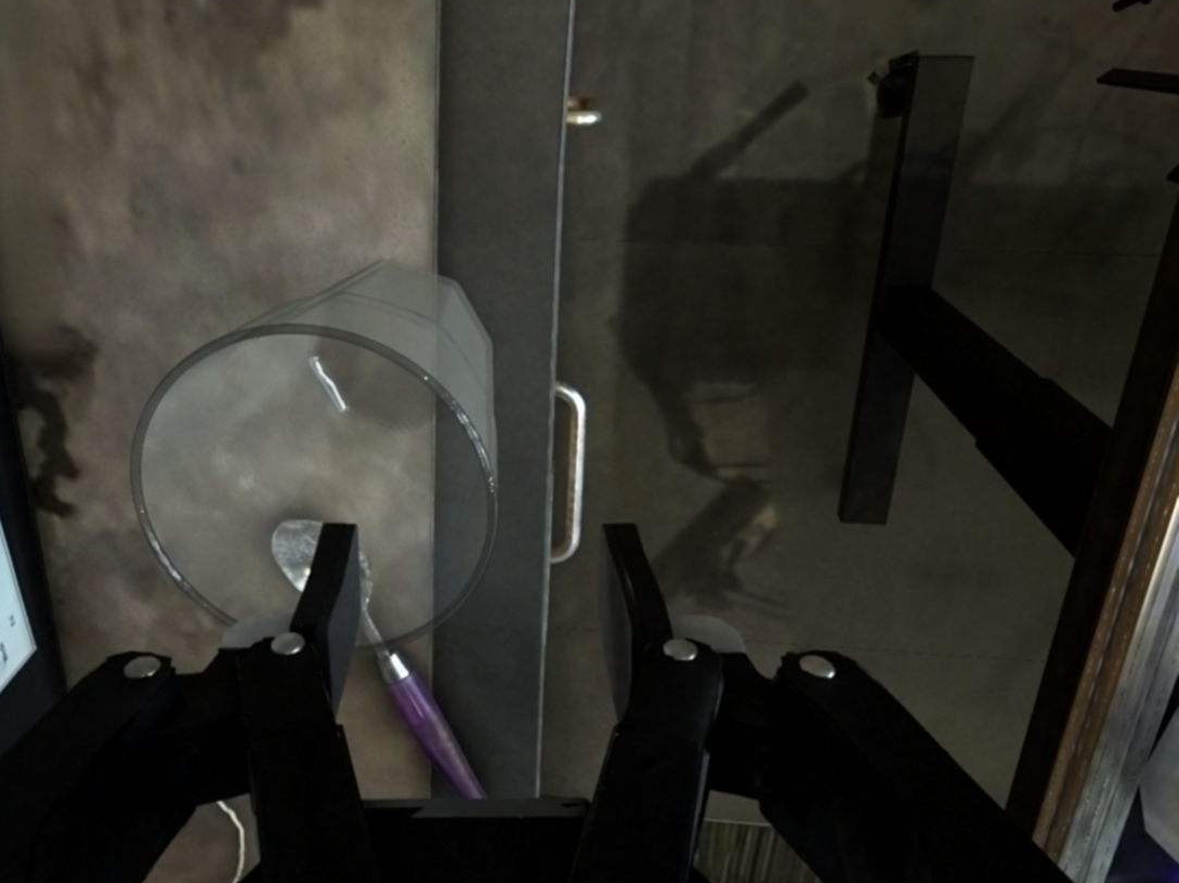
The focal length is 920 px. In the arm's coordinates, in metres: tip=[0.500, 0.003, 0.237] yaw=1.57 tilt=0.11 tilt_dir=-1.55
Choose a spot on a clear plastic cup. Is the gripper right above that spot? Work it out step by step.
Clear plastic cup: pixel (400, 403)
Going straight down, the gripper lands at: (528, 320)
Gap right in the picture ≈ -0.047 m
Gap up in the picture ≈ -0.031 m
Picture right, in the arm's axes = (cos(yaw), sin(yaw)) = (cos(1.57), sin(1.57)) = (0.001, 1.000)
Picture up, in the arm's axes = (-sin(yaw), cos(yaw)) = (-1.000, 0.001)
Move = gap right × picture right + gap up × picture up = -0.047 × (0.001, 1.000) + (-0.031) × (-1.000, 0.001) = (0.031, -0.047) m
New position = tip + move = (0.500, 0.003) + (0.031, -0.047) = (0.531, -0.044) m
Distance to move = √(0.031² + (-0.047)²) = 0.056 m
Lined up (within 0.02 m)? 0.056 ≥ 0.02, so no
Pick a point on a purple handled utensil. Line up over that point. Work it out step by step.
Purple handled utensil: pixel (453, 772)
Going straight down, the gripper lands at: (528, 320)
Gap right in the picture ≈ -0.028 m
Gap up in the picture ≈ -0.198 m
Picture right, in the arm's axes = (cos(yaw), sin(yaw)) = (cos(1.57), sin(1.57)) = (0.001, 1.000)
Picture up, in the arm's axes = (-sin(yaw), cos(yaw)) = (-1.000, 0.001)
Move = gap right × picture right + gap up × picture up = -0.028 × (0.001, 1.000) + (-0.198) × (-1.000, 0.001) = (0.198, -0.028) m
New position = tip + move = (0.500, 0.003) + (0.198, -0.028) = (0.698, -0.025) m
Distance to move = √(0.198² + (-0.028)²) = 0.200 m
Lined up before moving (within 0.02 m)? 0.200 ≥ 0.02, so no
